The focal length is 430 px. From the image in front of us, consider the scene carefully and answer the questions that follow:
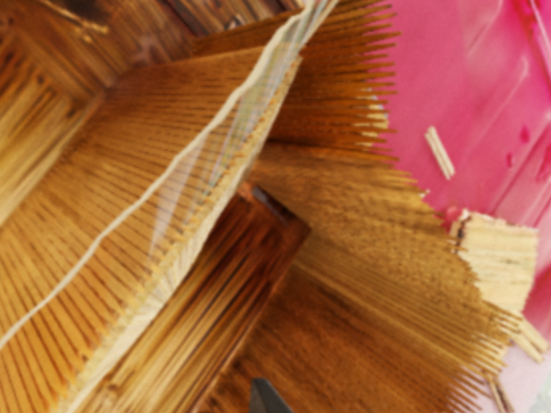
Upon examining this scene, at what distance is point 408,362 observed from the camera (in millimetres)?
128

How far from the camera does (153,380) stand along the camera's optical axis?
5.25 inches

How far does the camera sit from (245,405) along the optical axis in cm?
14.2

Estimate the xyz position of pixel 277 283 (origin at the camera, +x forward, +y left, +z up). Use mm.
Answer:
(160, 3, -25)

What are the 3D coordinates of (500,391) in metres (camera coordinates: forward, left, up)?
(0.305, -0.116, -0.099)

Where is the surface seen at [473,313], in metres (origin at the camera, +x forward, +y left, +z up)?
(0.117, -0.041, -0.022)

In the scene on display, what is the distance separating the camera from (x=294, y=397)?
13.7cm

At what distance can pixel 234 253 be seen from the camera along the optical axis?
0.14 metres

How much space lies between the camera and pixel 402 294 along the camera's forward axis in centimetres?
13.7

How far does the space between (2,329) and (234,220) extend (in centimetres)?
8.5

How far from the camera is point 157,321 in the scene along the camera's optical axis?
0.425ft

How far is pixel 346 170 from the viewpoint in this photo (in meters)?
0.09

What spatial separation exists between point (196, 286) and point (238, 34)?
0.254 ft

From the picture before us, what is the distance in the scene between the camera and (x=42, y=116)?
0.09m
